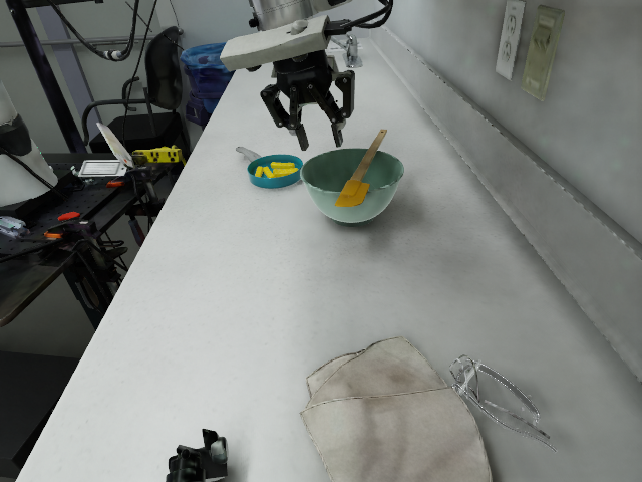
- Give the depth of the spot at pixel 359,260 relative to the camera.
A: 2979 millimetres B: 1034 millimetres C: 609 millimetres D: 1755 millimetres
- C
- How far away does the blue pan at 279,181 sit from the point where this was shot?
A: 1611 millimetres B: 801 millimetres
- B
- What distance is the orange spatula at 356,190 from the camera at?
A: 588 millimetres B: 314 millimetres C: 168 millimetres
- A
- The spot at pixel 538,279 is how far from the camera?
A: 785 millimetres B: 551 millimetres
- B
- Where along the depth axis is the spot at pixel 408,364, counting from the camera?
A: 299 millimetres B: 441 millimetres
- B
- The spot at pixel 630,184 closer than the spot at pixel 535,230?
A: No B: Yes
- B
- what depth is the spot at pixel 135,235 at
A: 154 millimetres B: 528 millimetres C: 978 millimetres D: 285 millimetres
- C
